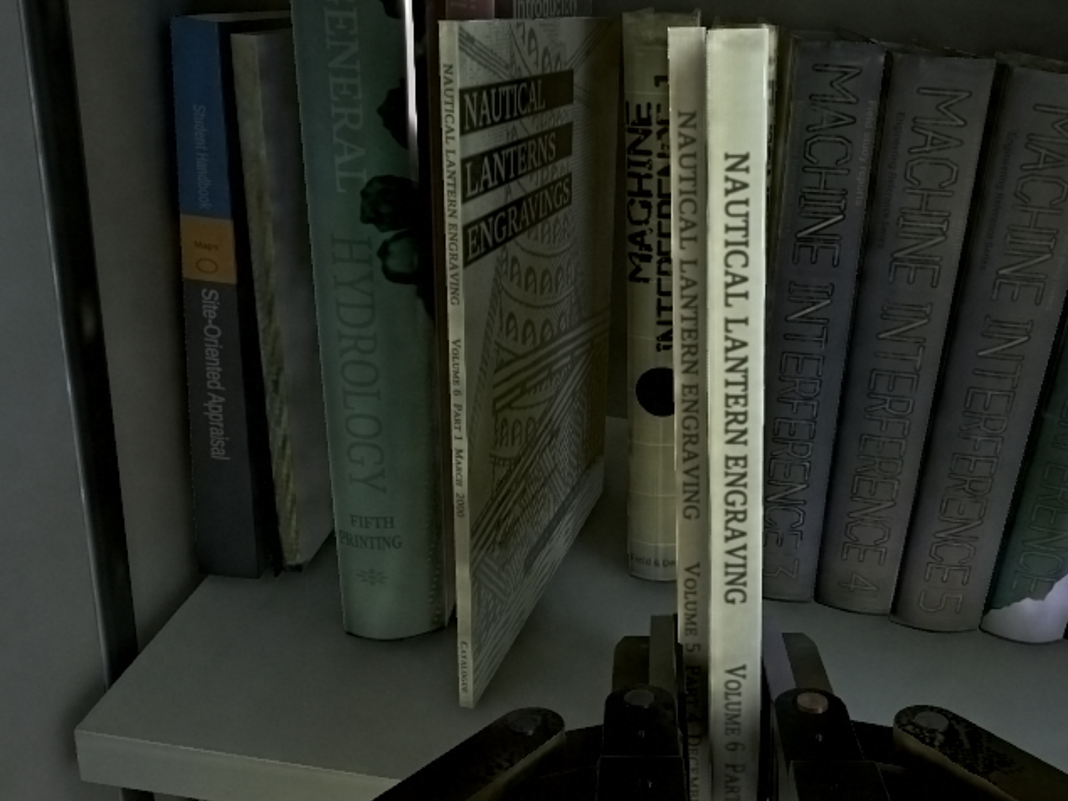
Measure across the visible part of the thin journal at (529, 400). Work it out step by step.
Physical size: about 24.4 cm
Edge pixels: (529, 18), (529, 615)
Size in the image = 615 - 18 = 597 px
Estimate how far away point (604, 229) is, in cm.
43.9
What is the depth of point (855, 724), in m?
0.15
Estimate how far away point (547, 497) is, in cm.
40.7
